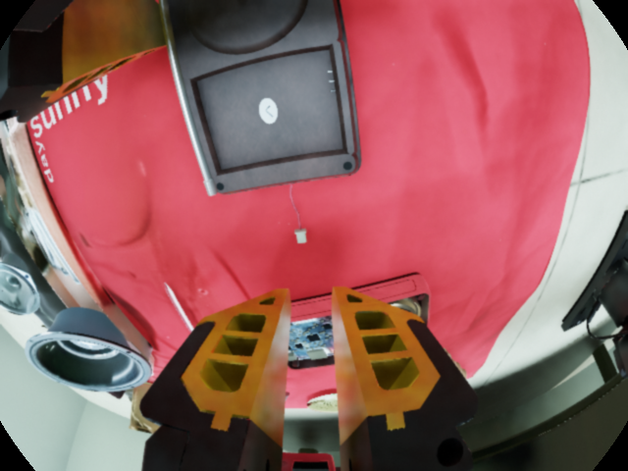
The perforated disc near x=328, y=406 is at a depth of 28.5 centimeters.
Between point x=304, y=358 and point x=243, y=123, the greater distance from the camera belongs to point x=304, y=358.
Point x=418, y=341 is at a depth of 6.0 centimeters.
Point x=304, y=358 lies at a distance from the perforated disc near x=328, y=406 of about 16.6 centimeters.
The 3D distance between point x=203, y=34 and point x=418, y=341 comes to 12.3 centimeters.
